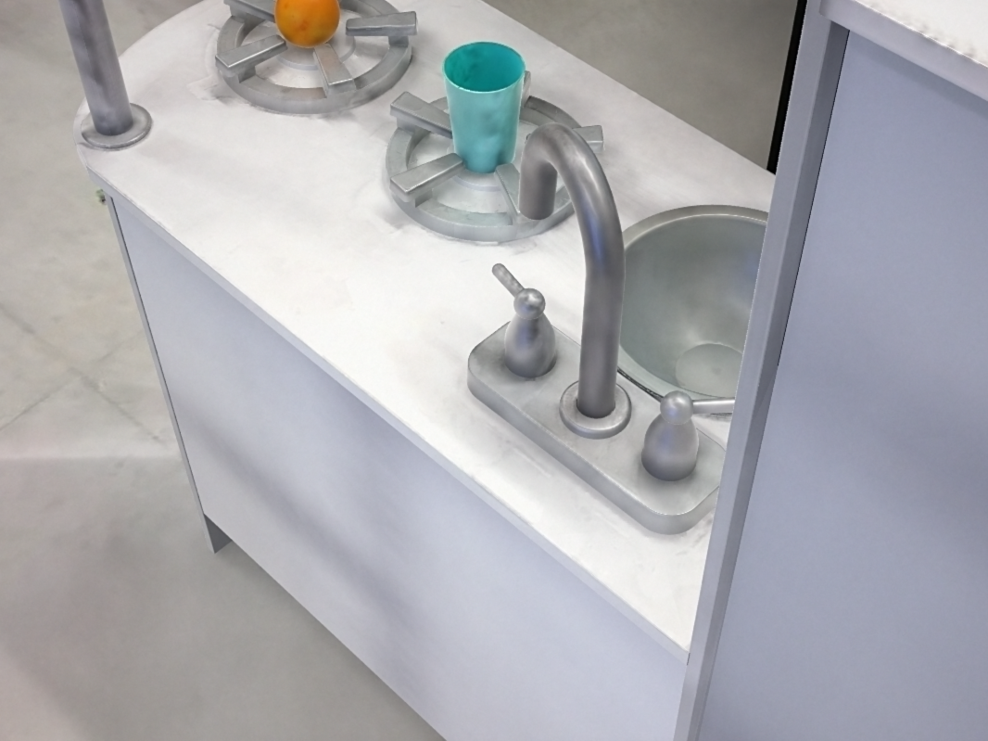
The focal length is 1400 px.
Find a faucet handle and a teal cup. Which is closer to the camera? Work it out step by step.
Faucet handle: at (537, 351), depth ≈ 74.2 cm
Teal cup: at (495, 86), depth ≈ 86.3 cm
Depths: 74.2 < 86.3
Closer to the camera: faucet handle
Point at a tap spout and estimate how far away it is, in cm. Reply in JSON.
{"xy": [548, 139], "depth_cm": 66.4}
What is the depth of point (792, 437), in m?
0.533
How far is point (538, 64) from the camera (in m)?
0.959
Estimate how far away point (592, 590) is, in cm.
72.2
